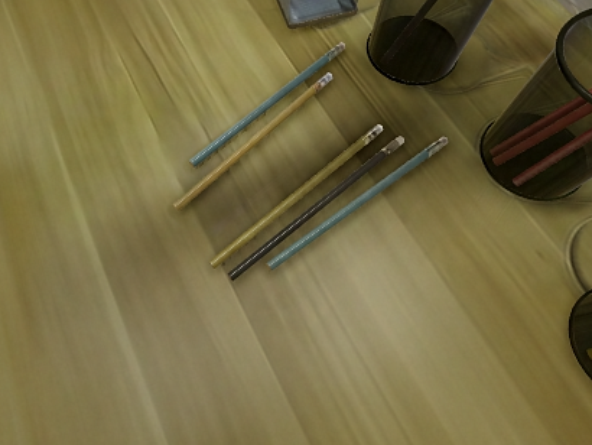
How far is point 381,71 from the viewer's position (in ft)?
1.237

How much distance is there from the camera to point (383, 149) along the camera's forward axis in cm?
33.7

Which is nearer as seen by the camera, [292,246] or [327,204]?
[292,246]

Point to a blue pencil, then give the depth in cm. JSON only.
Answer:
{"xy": [360, 202], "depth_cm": 31.4}

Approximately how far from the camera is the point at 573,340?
286 millimetres

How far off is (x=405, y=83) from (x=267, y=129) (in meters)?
0.134

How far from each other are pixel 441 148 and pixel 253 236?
0.570 ft

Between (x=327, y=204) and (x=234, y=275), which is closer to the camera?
(x=234, y=275)

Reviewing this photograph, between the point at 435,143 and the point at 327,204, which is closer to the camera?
the point at 327,204

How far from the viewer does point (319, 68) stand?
37.5 centimetres

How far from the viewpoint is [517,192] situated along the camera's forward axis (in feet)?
1.093

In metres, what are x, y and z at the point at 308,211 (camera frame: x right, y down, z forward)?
(0.008, -0.007, 0.307)

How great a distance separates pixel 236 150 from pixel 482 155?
203 millimetres

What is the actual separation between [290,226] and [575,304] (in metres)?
0.209

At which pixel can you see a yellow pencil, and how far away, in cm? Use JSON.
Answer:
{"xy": [253, 139], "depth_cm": 33.1}

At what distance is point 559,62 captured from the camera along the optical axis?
26.0 cm

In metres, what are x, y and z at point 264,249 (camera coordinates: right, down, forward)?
(-0.025, 0.021, 0.291)

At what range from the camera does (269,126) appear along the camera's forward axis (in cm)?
33.8

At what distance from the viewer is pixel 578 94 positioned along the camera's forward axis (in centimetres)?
25.3
